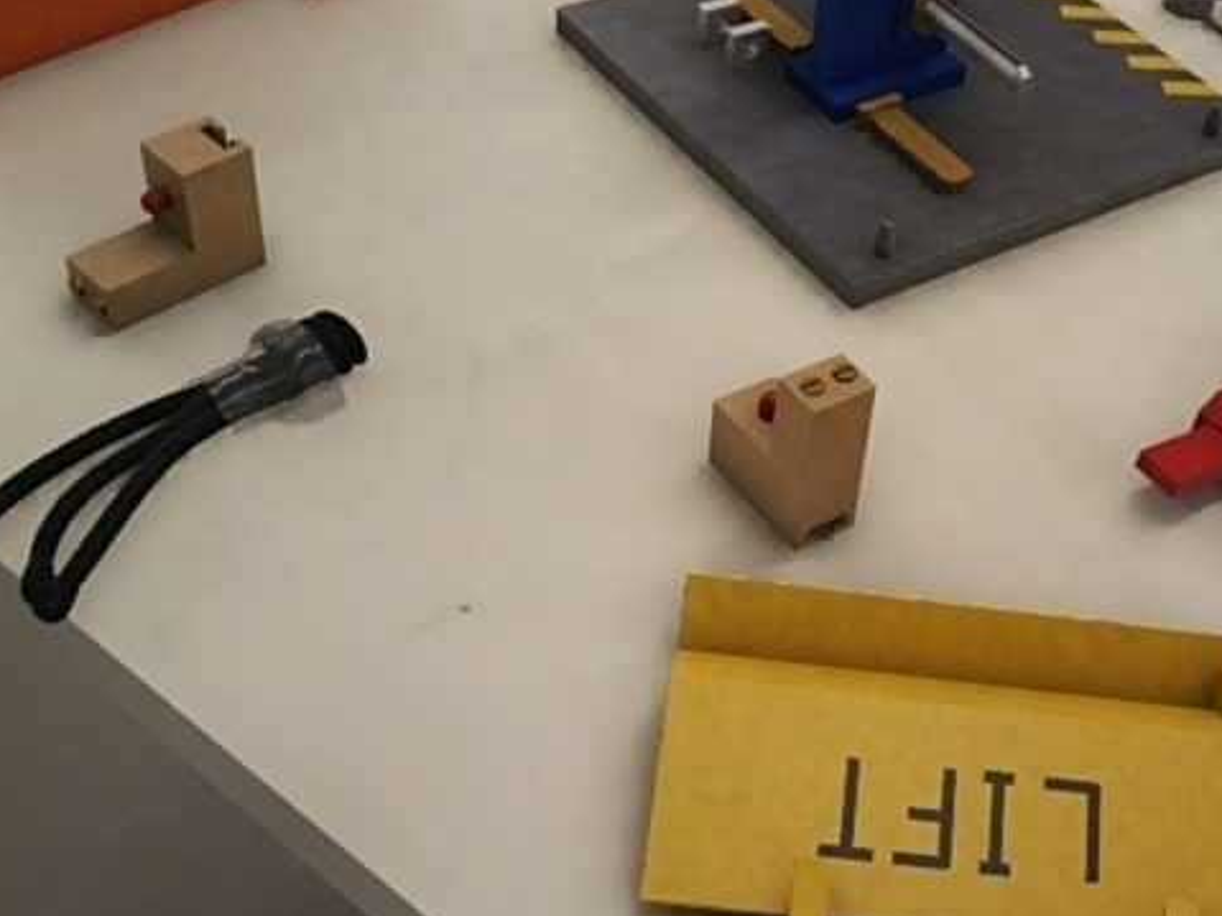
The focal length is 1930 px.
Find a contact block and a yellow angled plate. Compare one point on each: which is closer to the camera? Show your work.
Contact block: at (223, 223), depth: about 64.9 cm
Yellow angled plate: at (1016, 751), depth: about 53.4 cm
Compare the depths: 53.4 < 64.9
Closer: yellow angled plate
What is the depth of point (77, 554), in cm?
56.4
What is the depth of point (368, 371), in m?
0.64
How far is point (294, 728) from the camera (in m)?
0.54
